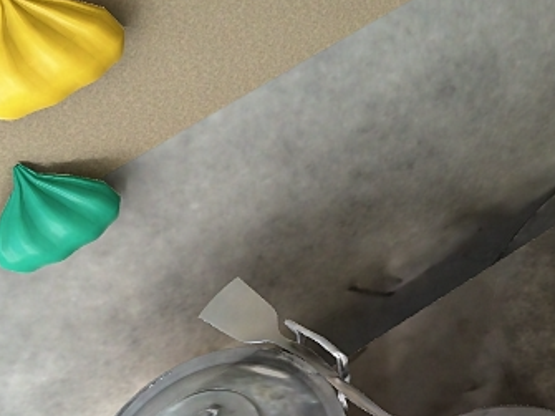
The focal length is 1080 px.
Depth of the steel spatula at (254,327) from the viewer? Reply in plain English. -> Roughly 1097 millimeters.
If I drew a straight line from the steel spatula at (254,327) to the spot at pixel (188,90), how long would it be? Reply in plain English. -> Best guess: 247 millimeters.
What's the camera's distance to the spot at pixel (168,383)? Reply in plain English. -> Somewhere near 1093 millimeters.
